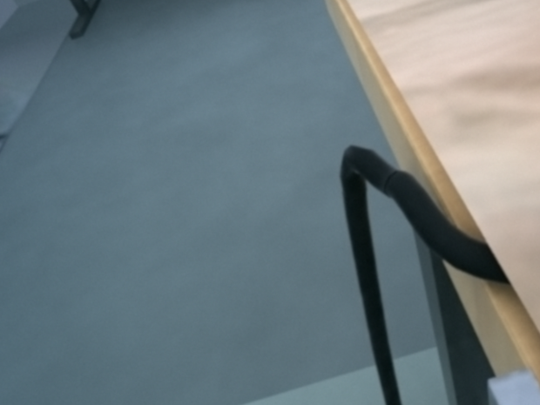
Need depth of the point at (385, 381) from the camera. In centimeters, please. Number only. 24.6
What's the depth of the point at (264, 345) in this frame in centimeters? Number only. 102.3
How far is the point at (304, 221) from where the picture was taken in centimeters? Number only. 124.4
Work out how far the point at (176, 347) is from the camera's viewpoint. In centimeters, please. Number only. 109.7
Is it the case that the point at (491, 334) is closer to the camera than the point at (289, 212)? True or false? true
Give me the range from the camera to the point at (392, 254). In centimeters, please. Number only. 107.4
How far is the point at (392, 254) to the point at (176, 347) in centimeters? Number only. 50.9
